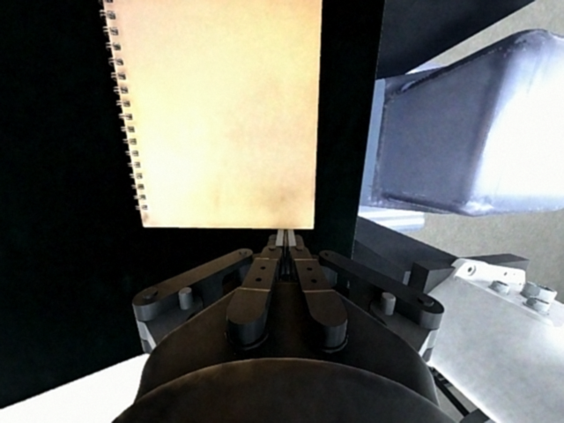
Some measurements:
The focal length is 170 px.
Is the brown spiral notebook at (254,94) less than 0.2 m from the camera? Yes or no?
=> yes
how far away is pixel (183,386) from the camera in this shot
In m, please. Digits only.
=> 0.024
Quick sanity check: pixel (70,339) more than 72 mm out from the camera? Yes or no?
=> yes
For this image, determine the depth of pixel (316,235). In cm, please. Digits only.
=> 19.9
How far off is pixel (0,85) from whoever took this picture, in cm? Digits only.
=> 11.6
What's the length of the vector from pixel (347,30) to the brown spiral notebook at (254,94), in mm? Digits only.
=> 112
